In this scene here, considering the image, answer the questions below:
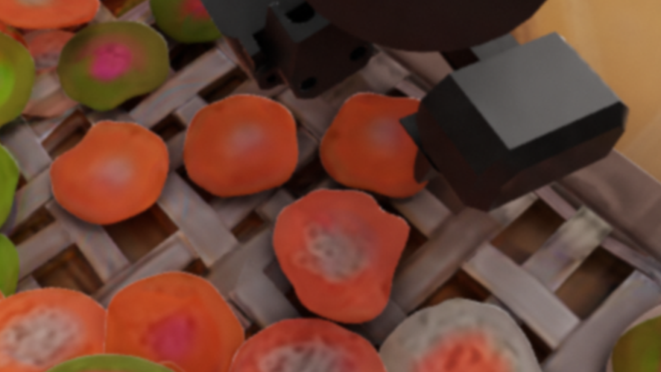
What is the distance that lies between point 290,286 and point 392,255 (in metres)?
0.051

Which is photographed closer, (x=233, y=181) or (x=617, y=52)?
(x=233, y=181)

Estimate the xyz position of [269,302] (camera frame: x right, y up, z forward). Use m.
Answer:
(-0.029, -0.055, 0.346)

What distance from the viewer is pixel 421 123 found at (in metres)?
0.250

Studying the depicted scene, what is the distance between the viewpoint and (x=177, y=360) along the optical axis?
12.65 inches

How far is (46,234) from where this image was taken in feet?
1.218

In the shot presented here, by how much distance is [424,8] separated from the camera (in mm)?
156

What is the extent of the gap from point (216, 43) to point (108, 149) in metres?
0.089

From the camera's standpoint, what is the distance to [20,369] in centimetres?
31.1

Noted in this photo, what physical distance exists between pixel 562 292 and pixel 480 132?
0.153 metres

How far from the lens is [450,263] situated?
0.351m

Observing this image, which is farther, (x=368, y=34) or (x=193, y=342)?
(x=193, y=342)

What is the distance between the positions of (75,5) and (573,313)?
313 millimetres

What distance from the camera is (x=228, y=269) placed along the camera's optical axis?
35.6 cm

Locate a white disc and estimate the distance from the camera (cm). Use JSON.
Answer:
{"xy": [502, 365], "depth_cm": 32.2}

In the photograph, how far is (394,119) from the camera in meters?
0.383

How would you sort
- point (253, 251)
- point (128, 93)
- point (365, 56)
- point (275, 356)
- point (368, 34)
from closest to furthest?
point (368, 34) → point (365, 56) → point (275, 356) → point (253, 251) → point (128, 93)

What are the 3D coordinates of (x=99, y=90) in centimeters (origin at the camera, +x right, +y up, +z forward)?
(-12.9, 5.3, 40.1)
